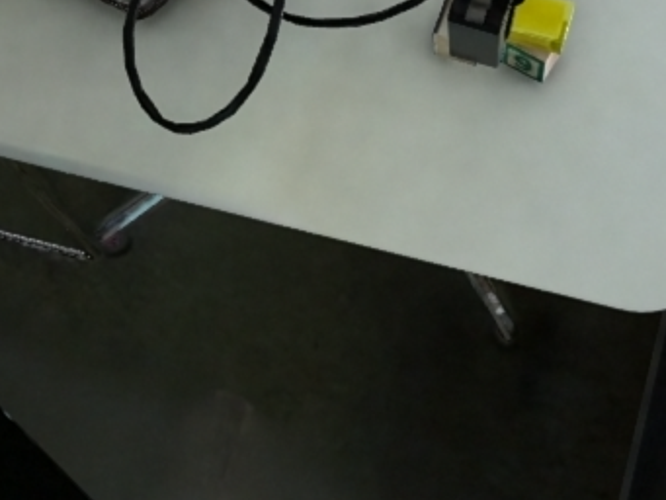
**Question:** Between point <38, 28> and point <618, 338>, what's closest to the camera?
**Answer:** Point <38, 28>.

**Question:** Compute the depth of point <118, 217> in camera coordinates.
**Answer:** 1.46 m.

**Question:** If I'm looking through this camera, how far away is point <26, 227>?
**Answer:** 1.51 m.

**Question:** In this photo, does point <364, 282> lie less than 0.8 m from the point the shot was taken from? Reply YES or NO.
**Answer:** NO.

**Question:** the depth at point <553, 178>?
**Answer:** 0.70 m.

